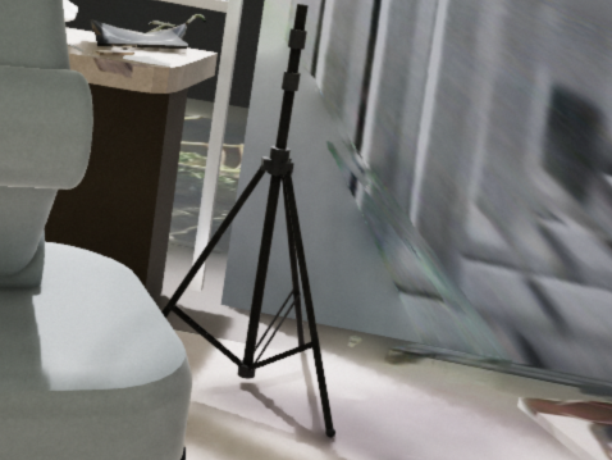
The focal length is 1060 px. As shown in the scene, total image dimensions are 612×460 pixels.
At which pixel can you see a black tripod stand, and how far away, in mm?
[278,156], 1891 mm

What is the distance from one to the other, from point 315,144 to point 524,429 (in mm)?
738

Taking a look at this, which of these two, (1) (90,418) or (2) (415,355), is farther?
(2) (415,355)

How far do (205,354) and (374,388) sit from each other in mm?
345

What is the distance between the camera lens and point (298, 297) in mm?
2134

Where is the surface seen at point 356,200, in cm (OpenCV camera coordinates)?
(11.1, -6.5, 232.5)

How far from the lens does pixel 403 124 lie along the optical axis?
2.271 meters

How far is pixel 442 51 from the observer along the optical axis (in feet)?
7.294

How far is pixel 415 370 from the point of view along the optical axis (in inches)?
87.87

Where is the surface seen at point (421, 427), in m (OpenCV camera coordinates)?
(0.214, 0.364, 1.976)

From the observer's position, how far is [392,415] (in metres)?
2.003

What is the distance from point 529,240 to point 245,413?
0.775 metres

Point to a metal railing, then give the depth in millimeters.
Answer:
[218,121], 2375 millimeters

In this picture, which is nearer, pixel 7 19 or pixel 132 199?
pixel 7 19

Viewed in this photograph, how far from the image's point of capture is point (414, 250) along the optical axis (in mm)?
2340

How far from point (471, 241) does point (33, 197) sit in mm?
1188

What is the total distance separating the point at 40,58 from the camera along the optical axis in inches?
52.41

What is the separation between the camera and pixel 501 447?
6.393ft

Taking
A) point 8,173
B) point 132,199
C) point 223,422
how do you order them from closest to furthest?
point 8,173
point 223,422
point 132,199
